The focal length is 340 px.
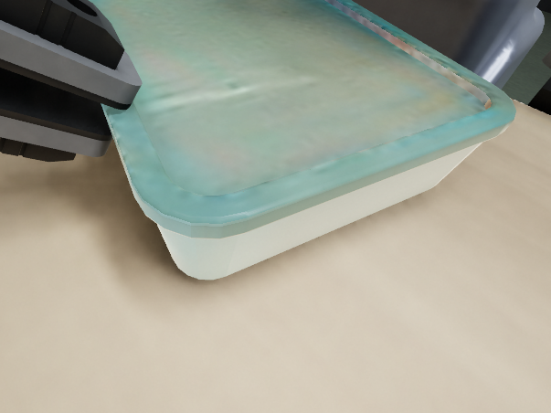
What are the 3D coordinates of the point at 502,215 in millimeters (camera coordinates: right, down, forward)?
(78, 3, 125)

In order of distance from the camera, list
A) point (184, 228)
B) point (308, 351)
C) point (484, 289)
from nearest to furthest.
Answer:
1. point (184, 228)
2. point (308, 351)
3. point (484, 289)

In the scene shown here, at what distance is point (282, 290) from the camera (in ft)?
0.302

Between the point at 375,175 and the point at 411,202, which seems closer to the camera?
the point at 375,175

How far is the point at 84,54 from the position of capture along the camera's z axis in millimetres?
65

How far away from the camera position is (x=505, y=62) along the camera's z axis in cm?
40.0

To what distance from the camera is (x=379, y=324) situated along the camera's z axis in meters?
0.090

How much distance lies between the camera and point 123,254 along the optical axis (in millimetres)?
91

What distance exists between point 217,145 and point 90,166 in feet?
0.198

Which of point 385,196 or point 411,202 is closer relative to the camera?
point 385,196

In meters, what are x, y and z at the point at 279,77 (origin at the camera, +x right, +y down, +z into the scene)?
(0.001, -0.039, 0.101)

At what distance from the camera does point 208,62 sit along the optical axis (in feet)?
0.331

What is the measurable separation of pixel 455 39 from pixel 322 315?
35.1 cm

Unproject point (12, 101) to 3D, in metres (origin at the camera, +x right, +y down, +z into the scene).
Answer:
(-0.053, -0.021, 0.064)

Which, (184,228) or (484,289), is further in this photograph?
(484,289)

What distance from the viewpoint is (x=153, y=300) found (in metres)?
0.084

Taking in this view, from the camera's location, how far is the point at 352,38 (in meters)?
0.128

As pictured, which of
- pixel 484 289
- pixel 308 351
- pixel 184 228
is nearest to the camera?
pixel 184 228

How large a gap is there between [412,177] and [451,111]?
0.91 inches

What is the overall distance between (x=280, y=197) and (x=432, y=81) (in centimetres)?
8.0

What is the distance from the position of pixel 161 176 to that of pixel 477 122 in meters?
0.083

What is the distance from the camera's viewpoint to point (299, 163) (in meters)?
0.077

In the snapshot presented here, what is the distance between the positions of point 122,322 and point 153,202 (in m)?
0.038
